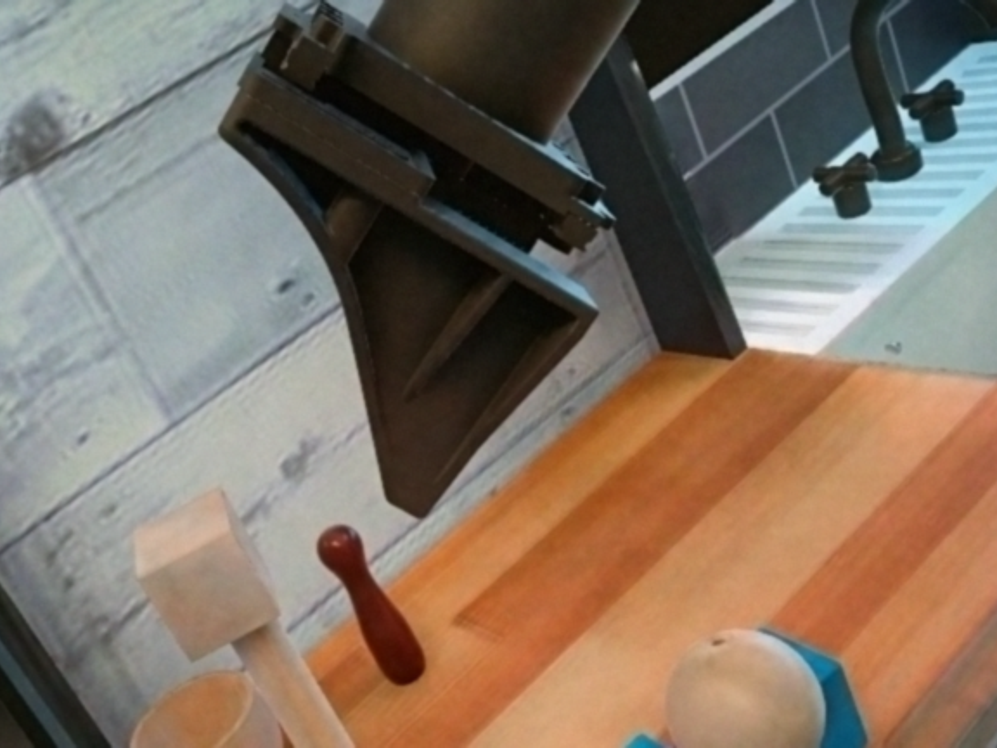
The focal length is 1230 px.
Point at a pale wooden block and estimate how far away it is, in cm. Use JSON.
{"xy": [203, 553], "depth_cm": 32.1}
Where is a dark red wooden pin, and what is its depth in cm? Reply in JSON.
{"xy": [373, 613], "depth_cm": 46.1}
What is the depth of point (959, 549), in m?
0.409
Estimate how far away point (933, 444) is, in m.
0.461
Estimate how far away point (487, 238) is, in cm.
29.8
